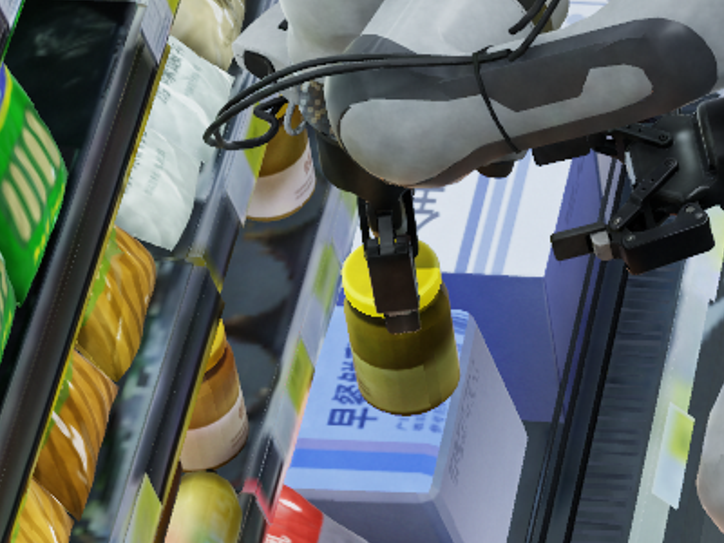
1. What is the distance between the surface at (361, 20) and the surface at (685, 147), measured point to point in metres? Reply in plain English.
Around 0.37 m.
2. I'd like the distance from the camera to the surface at (685, 147). Use metres. Reply in plain English.
Roughly 2.97 m.
3. Which is the more distant of the surface at (525, 366) and the surface at (181, 66)? Reply in plain English.
The surface at (525, 366) is further away.
4. What distance separates the surface at (509, 388) from the camera in metres? Reply in plain English.
Roughly 3.44 m.
5. Depth to the surface at (180, 232), please. Use metres. Reply in plain English.
2.89 m.
6. How much is the distance from the surface at (181, 66) to the surface at (180, 232) in metres? Reply in plain English.
Looks like 0.12 m.
7. If I'm looking through this camera, how far away is the surface at (361, 20) in metres? Reply in plain English.
About 2.68 m.
8. How far off is the surface at (623, 227) from whoever took this picture in metres? Reply in plain English.
2.93 m, roughly.
